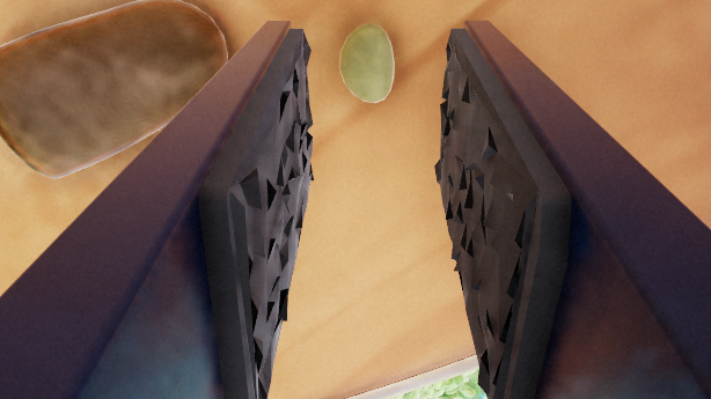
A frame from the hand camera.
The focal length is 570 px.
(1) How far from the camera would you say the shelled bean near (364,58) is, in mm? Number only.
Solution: 95
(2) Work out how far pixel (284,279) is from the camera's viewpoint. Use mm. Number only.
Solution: 63
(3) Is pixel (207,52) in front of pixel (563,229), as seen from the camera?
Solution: No
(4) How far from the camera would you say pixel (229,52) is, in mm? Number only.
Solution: 103
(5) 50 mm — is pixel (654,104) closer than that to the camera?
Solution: No
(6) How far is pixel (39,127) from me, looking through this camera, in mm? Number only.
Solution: 93
